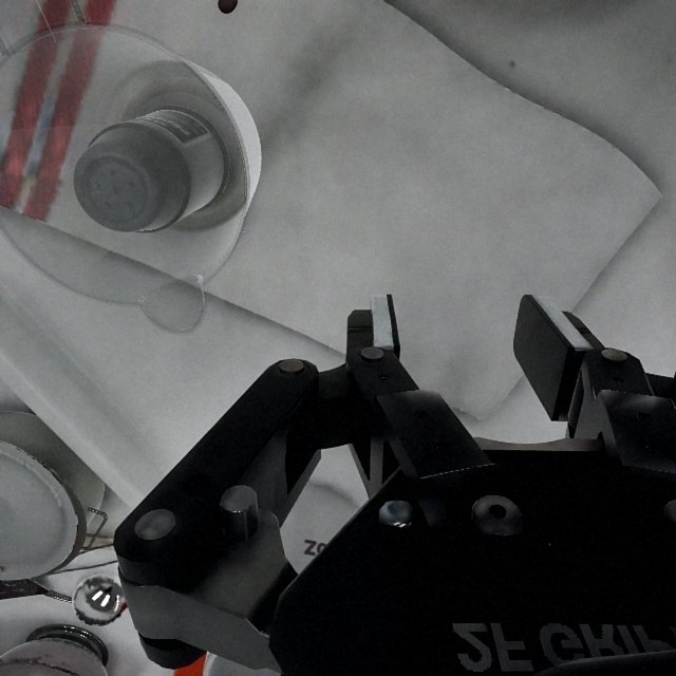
the small steel ladle relative to gripper ... Left 7.7 inches, down 9.4 inches, forward 2.9 inches
in-plane offset from the gripper's centerline to the grey pepper shaker ... Left 3.8 inches, up 1.9 inches
planar end effector move to the spot at (53, 388) ... Left 7.2 inches, down 2.9 inches
planar end effector move to the spot at (632, 117) ... Right 3.5 inches, up 2.1 inches
the spot at (368, 299) lateral offset from jaws ... Left 0.9 inches
